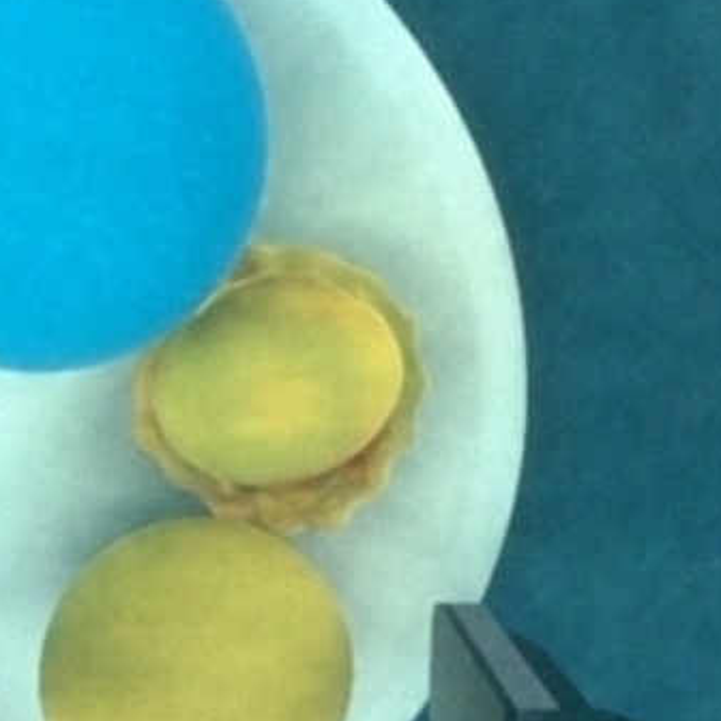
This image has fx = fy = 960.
Operator: Which is farther away in this picture, the yellow ball at (x=232, y=717) or the spot at (x=3, y=473)?
Robot: The spot at (x=3, y=473)
Operator: Which is farther away in this picture, the spot at (x=151, y=661) or the spot at (x=668, y=719)?
Robot: The spot at (x=668, y=719)
Operator: Which is farther away in this picture, the spot at (x=674, y=249) or the spot at (x=222, y=1)?
Robot: The spot at (x=674, y=249)
Operator: Which is farther away in this picture, the spot at (x=359, y=170) or the spot at (x=104, y=41)?
Robot: The spot at (x=359, y=170)
Operator: How far from the spot at (x=3, y=473) is the yellow ball at (x=232, y=717)?
Robot: Around 6.4 centimetres
Operator: Calculate the distance from the spot at (x=222, y=1) to the spot at (x=674, y=249).
Robot: Around 10.6 centimetres
